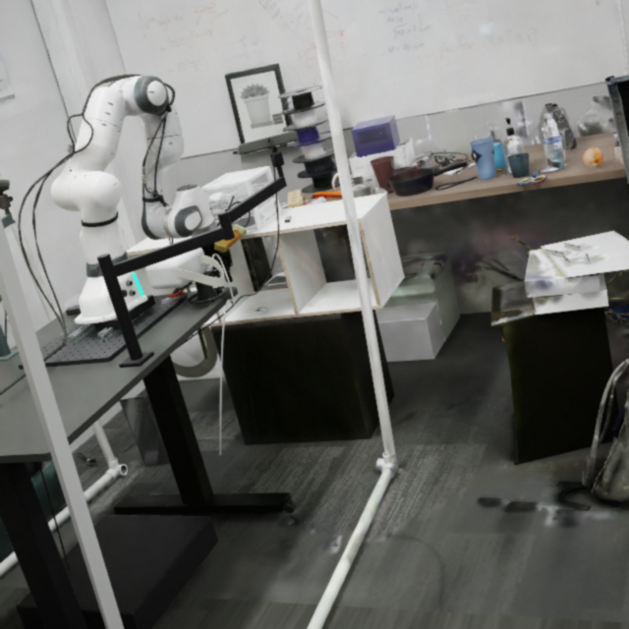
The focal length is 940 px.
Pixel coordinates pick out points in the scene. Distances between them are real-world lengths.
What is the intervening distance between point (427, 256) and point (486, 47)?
0.90 m

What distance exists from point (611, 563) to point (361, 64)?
236.6 centimetres

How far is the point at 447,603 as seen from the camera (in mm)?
2350

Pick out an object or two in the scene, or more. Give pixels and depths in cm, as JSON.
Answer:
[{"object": "black pan", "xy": [399, 181], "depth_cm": 341.7}, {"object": "sheet", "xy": [594, 253], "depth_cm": 277.6}, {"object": "rucksack", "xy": [613, 475], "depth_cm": 255.7}, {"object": "filament spool", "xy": [316, 148], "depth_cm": 389.9}]

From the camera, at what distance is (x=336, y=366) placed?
322.3cm

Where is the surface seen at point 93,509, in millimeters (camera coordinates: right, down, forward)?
(-772, 682, 3283)

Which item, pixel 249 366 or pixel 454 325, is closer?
pixel 249 366

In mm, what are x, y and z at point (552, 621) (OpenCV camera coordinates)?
(559, 720, 2200)

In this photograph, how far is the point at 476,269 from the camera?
409.7 centimetres

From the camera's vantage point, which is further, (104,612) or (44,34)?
(44,34)

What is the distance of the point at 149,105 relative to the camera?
2629 millimetres

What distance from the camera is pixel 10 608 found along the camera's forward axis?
280.8cm

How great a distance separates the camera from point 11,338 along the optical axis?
11.633 feet

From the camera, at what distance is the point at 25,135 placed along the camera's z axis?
3895 mm

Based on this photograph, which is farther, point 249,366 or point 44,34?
point 44,34

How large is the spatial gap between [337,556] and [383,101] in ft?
6.76

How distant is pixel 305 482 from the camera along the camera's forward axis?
3109 millimetres

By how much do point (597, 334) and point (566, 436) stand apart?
33.7 cm
